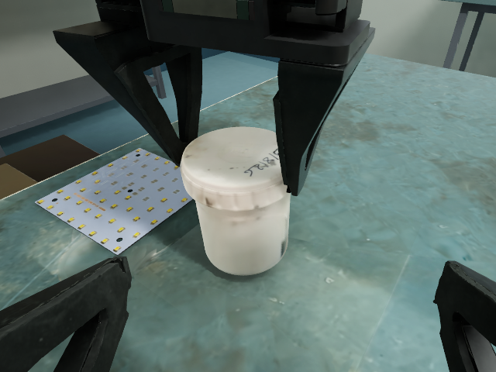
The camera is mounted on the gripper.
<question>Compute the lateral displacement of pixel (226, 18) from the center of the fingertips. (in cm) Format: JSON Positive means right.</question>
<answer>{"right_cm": -1.7}</answer>
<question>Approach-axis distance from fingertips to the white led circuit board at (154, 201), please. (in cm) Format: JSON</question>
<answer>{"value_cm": 14.7}</answer>
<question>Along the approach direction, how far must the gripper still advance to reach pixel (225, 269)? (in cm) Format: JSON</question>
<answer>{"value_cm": 7.3}</answer>
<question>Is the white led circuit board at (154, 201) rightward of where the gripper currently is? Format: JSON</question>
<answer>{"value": false}</answer>
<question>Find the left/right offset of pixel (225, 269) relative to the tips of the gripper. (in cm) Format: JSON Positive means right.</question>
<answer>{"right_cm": -3.7}</answer>
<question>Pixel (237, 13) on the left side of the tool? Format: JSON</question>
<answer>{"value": true}</answer>
